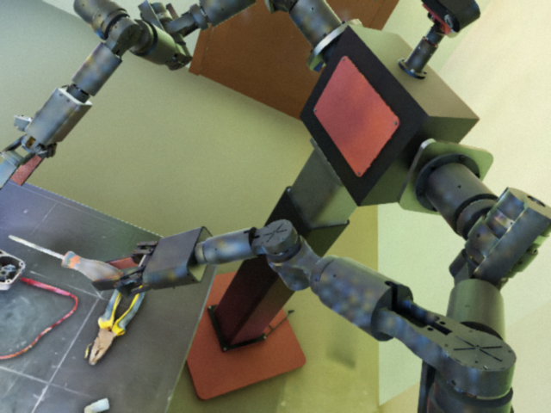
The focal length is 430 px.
Q1. If I'm looking through this camera, how far away is the socket wrench seen at (99, 403)?
(a) 40 centimeters (b) 130 centimeters (c) 72 centimeters
A1. c

Q2. Give me the range from the camera to the point at (146, 1).
(a) 47 centimeters (b) 101 centimeters
A2. b

Q3. Quick one: depth of the point at (503, 322)?
(a) 100 centimeters (b) 30 centimeters (c) 55 centimeters
A3. c

